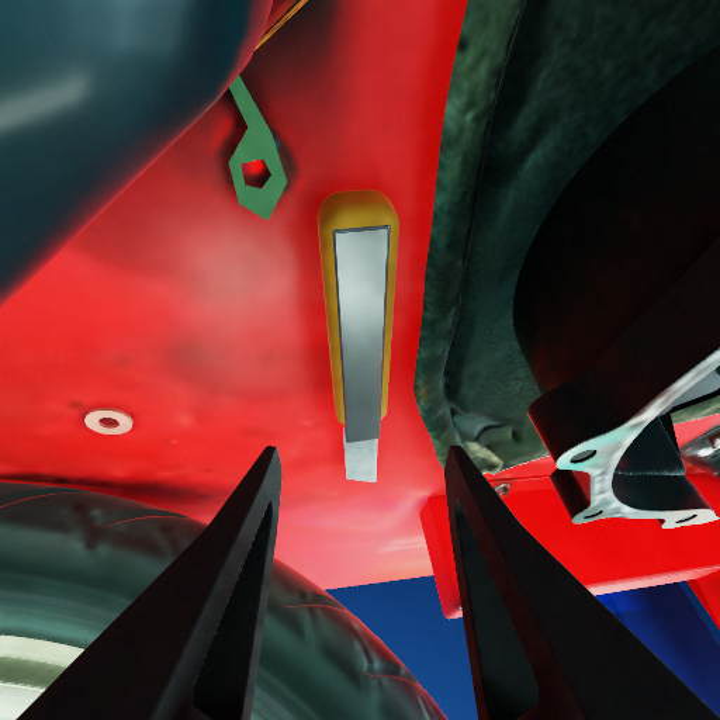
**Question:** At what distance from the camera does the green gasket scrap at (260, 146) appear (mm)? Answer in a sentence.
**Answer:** The range from the camera to the green gasket scrap at (260, 146) is 105 mm.

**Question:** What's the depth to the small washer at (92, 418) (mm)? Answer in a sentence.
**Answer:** Relative to the camera, the small washer at (92, 418) sits at a depth of 173 mm.

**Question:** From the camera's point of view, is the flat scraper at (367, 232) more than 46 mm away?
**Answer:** Yes.

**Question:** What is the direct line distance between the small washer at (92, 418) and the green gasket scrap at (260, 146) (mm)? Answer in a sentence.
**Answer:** The estimated distance from the green gasket scrap at (260, 146) to the small washer at (92, 418) is 140 mm.

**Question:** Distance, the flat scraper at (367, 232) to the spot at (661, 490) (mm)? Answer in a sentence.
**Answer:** From the flat scraper at (367, 232) to the spot at (661, 490) it is 146 mm.

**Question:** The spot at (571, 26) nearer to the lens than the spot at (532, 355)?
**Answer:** Yes.

